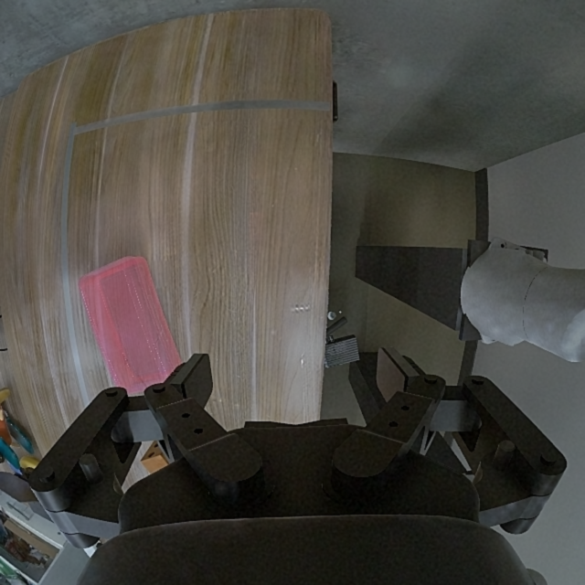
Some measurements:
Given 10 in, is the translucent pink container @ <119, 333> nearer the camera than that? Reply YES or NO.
NO.
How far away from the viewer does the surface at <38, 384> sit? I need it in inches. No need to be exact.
The camera is 19 in from the surface at <38, 384>.
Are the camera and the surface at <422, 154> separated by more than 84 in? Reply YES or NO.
NO.
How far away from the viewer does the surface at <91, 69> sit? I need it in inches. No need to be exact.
I'd say 14 in.
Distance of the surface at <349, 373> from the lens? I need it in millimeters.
I'd estimate 1355 mm.
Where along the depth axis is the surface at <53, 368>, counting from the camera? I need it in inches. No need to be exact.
18 in or so.
